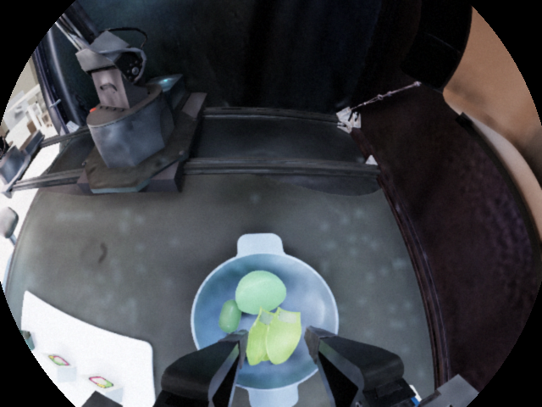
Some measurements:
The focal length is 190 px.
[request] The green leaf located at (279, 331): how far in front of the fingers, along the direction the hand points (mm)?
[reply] approx. 38 mm
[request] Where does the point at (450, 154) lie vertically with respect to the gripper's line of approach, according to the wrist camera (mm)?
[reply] up: 158 mm
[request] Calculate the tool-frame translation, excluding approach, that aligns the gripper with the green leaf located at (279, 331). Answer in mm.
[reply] right: 3 mm / down: 30 mm
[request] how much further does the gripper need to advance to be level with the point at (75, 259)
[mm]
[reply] approx. 45 mm
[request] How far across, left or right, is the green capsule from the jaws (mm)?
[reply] left: 45 mm
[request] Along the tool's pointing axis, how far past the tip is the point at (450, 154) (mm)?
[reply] approx. 59 mm
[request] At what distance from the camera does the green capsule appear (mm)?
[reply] approx. 152 mm
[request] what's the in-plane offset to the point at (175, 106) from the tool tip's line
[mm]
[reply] left: 191 mm / up: 281 mm
